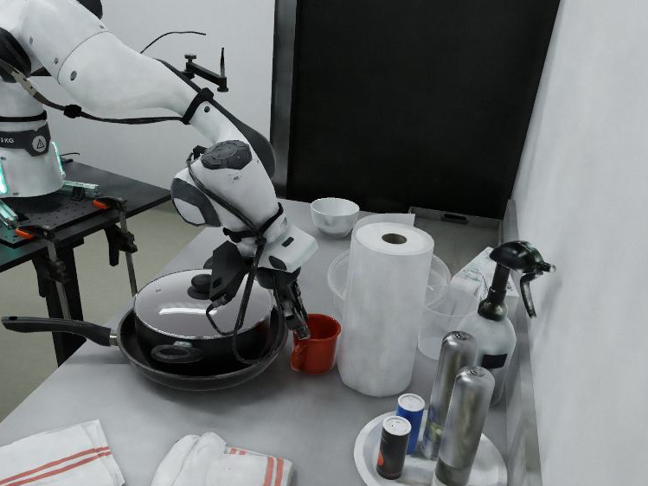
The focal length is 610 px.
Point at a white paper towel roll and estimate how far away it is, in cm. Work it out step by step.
Location: (382, 370)
Endpoints: (375, 395), (395, 213)
Span in pixels = sqrt((395 - 375)^2 + (395 - 213)^2) = 183 px
Actual span ≈ 32.5 cm
Distance = focal length * actual span / span in pixels = 610 * 32.5 / 183 = 108.3 cm
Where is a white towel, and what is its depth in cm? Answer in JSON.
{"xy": [76, 482], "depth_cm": 84.7}
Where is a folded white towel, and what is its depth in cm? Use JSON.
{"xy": [211, 472], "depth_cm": 86.7}
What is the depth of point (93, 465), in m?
0.88
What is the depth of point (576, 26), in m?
1.19
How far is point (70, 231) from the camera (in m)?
1.33
